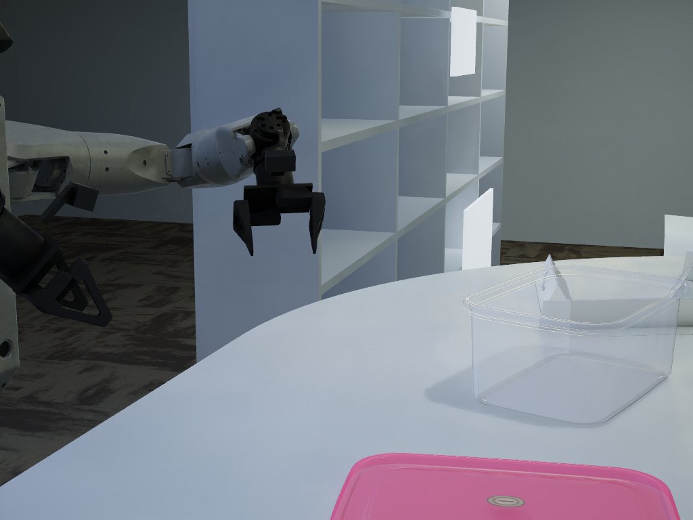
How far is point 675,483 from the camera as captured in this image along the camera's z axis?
33.08 inches

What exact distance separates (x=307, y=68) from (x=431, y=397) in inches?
62.70

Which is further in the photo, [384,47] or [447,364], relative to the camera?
[384,47]

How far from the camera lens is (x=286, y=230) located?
2606mm

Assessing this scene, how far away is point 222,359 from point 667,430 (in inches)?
18.66

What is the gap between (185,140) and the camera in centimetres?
204.2

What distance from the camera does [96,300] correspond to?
44.13 inches

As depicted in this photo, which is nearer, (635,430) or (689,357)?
(635,430)

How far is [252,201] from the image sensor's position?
1597mm

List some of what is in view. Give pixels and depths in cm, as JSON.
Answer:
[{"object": "clear plastic container", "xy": [606, 352], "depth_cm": 94.4}]

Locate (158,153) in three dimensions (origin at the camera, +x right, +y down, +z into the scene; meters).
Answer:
(-0.354, -0.201, 2.006)

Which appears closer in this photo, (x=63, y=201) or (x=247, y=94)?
(x=63, y=201)

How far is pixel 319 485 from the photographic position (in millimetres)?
833

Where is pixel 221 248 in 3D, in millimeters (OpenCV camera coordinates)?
(-313, -30, 2663)

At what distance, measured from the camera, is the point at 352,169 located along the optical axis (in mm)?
3375

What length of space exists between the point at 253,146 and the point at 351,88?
1.72 metres

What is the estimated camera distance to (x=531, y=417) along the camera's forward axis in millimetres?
987

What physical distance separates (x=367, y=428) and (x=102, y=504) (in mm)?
259
